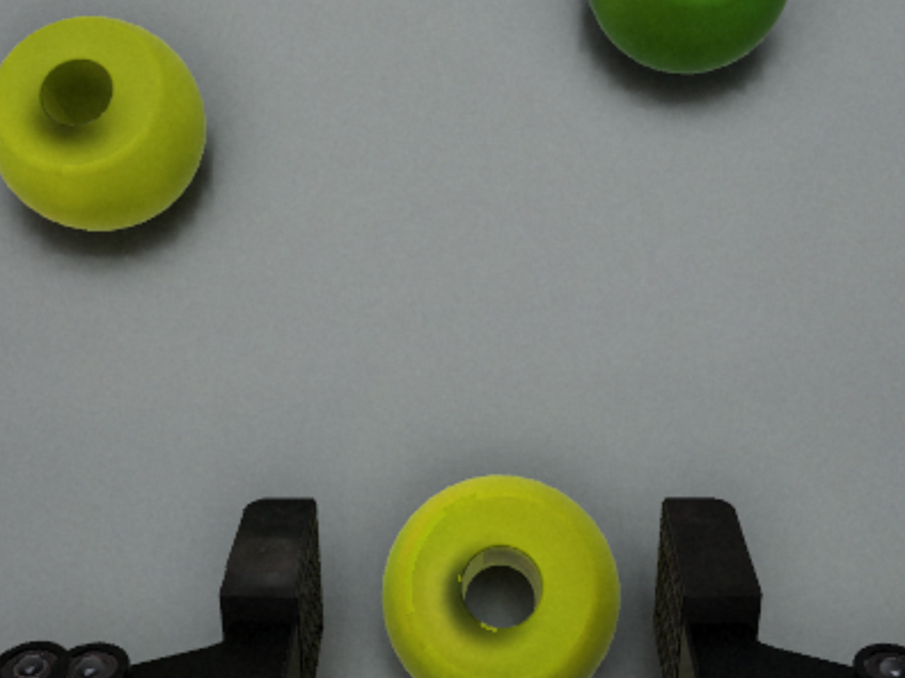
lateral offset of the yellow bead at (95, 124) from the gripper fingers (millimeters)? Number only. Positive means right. -49
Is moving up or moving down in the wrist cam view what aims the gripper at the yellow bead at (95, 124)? up
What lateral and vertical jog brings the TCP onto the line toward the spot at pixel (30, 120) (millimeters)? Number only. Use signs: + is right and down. (-58, -42)
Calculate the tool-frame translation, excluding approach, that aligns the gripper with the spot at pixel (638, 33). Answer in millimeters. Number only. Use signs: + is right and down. (21, -49)
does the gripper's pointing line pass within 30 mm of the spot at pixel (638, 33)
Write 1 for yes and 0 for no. 0
